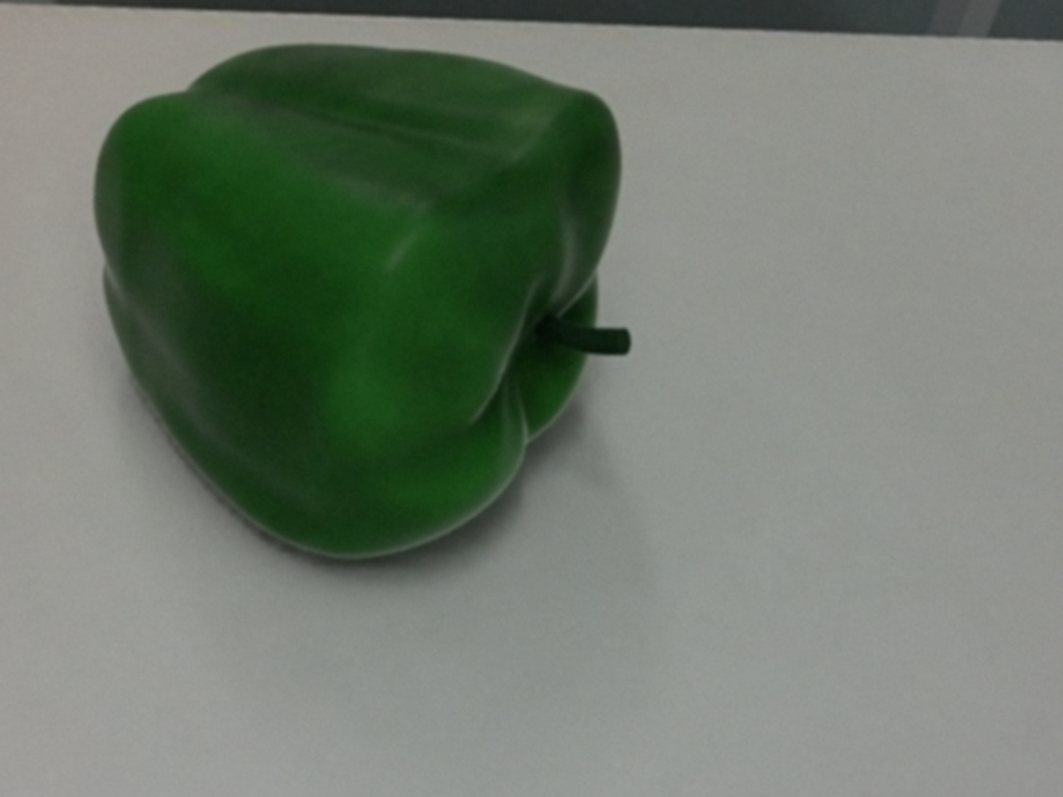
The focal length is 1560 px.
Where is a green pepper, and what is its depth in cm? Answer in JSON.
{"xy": [265, 200], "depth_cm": 24.2}
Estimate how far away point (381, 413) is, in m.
0.241
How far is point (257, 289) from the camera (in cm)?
24.3
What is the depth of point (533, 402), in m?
0.277
